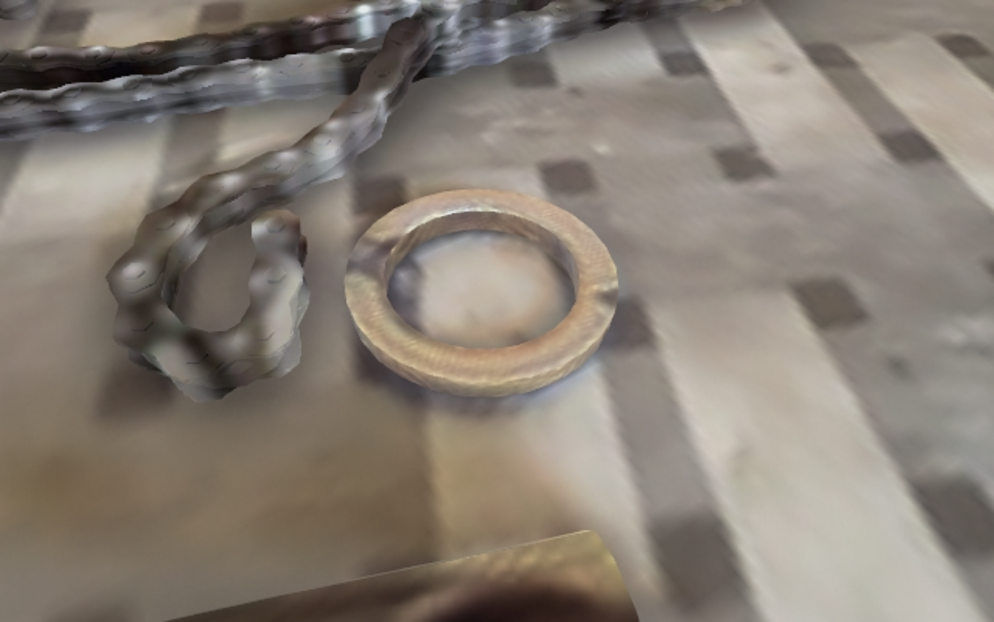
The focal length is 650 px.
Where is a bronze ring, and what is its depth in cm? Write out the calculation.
Pixel: (390, 339)
Edges: (344, 292), (617, 292)
Span in pixels = 617 - 344 = 273 px
True span ≈ 5.0 cm
Depth = focal length · true span / span in pixels = 650 · 5.0 / 273 = 11.9 cm
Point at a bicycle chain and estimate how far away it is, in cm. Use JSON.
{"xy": [163, 84], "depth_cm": 15.5}
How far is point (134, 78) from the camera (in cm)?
15.6
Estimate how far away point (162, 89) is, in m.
0.154
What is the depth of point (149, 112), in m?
0.157
